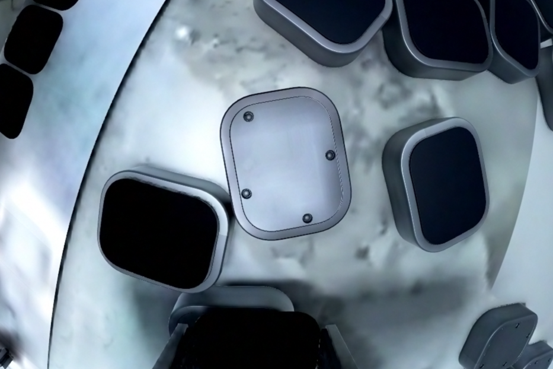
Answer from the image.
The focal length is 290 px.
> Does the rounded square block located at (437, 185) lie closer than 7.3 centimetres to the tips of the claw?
No.
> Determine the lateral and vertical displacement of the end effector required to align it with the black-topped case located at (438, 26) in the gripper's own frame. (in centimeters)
Right by 8.8 centimetres, up by 14.3 centimetres.
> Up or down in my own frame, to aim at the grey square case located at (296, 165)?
Up.
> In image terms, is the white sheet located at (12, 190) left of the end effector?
Yes.
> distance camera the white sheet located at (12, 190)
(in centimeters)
About 13.5 centimetres.
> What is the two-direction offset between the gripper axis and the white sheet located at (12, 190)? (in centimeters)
Left by 15.7 centimetres, up by 5.7 centimetres.
